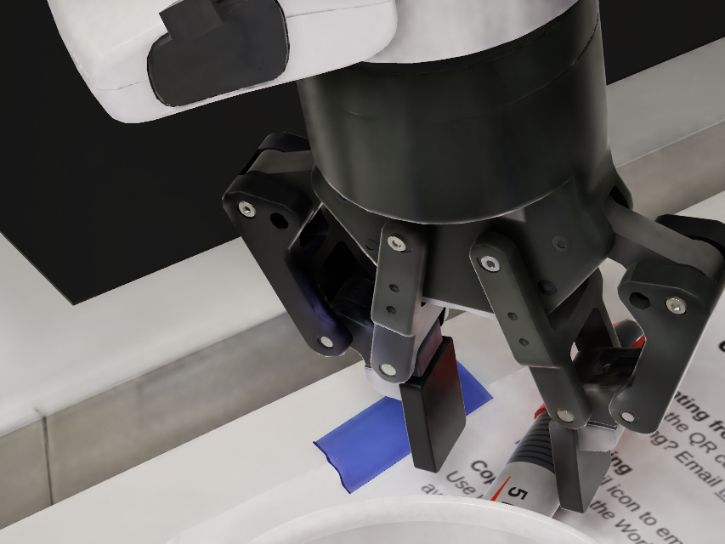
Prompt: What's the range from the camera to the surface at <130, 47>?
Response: 48.1 cm

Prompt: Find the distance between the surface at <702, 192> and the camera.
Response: 80.9 cm

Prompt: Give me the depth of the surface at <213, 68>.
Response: 49.0 cm

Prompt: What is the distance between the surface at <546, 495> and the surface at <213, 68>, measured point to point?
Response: 20.5 cm

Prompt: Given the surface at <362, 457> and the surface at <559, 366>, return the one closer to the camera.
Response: the surface at <559, 366>

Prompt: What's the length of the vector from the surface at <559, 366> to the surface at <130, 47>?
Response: 16.3 cm

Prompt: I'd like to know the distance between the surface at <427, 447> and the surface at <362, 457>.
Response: 3.8 cm

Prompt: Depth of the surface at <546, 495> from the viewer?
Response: 64.4 cm

